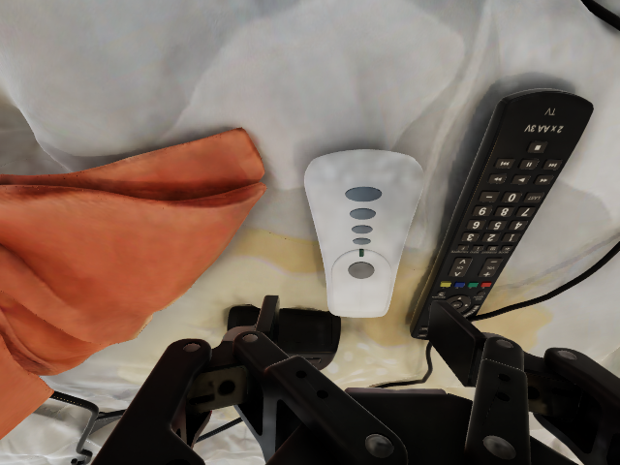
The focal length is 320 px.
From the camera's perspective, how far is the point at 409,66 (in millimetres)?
159

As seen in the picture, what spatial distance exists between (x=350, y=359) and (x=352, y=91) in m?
0.268

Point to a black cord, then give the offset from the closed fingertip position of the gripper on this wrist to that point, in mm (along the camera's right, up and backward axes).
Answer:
(575, 280), offset (185, 2, -79)

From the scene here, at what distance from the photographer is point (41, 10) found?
0.446 feet

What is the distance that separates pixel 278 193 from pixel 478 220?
0.130m

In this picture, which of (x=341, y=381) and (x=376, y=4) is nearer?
(x=376, y=4)

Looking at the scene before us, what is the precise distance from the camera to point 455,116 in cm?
18.0

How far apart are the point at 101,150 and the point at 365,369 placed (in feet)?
1.021

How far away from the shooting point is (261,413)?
0.350 feet

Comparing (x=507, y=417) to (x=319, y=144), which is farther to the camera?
(x=319, y=144)

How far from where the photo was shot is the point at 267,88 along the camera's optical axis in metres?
0.156

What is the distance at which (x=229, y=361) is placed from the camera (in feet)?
0.348

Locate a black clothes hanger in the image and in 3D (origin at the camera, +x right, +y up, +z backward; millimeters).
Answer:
[96,419], at (-239, -210, -356)

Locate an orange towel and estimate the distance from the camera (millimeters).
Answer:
(59, 290), 196 millimeters

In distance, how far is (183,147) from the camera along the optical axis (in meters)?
0.173

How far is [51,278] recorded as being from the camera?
0.193 m

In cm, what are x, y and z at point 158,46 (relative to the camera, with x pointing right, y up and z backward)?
(-6.8, 8.4, -14.3)

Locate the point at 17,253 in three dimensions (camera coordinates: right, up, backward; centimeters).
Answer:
(-17.1, -1.2, -18.6)

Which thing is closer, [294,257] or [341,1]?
[341,1]

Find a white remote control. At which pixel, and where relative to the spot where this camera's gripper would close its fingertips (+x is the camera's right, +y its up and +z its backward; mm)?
(348, 193), offset (-3, 59, 10)

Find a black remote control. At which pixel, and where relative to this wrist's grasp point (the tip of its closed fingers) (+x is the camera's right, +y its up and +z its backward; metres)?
(550, 137), offset (0.109, 0.092, -0.005)

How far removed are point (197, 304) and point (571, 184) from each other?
29.3 centimetres
